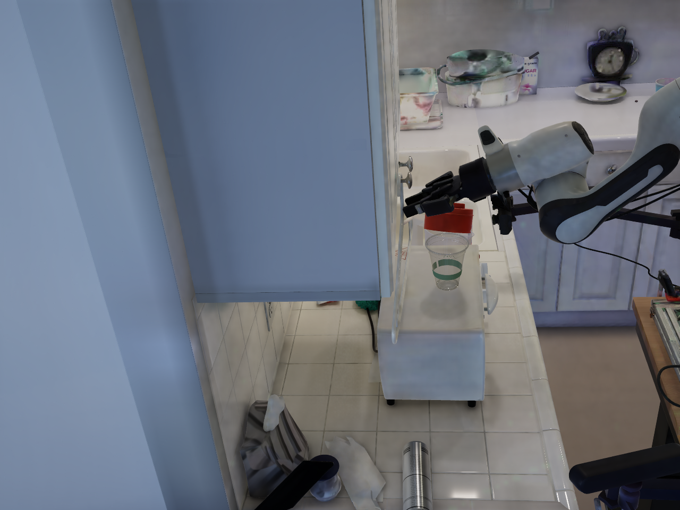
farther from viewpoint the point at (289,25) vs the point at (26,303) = the point at (26,303)
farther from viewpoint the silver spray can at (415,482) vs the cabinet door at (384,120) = the silver spray can
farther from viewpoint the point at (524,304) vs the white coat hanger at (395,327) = the point at (524,304)
